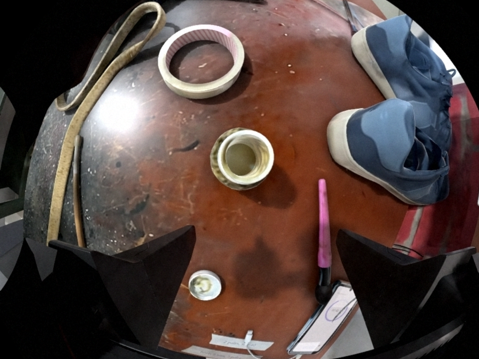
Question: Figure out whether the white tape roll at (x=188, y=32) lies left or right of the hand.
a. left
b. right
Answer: a

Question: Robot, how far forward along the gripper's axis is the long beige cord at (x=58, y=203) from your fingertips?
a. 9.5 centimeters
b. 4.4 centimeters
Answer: b

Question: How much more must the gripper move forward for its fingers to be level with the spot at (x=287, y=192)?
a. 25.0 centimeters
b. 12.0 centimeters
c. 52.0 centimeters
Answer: b

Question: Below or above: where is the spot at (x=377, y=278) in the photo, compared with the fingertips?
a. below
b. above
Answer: a

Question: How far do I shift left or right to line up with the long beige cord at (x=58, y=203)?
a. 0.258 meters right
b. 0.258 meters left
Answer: b

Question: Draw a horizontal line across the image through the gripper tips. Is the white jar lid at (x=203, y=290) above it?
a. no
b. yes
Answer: a

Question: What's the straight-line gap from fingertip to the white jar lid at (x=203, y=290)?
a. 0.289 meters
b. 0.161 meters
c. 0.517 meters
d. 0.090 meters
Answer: b

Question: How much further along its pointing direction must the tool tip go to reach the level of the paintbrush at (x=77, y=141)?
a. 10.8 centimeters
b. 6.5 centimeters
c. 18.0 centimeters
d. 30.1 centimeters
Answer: b

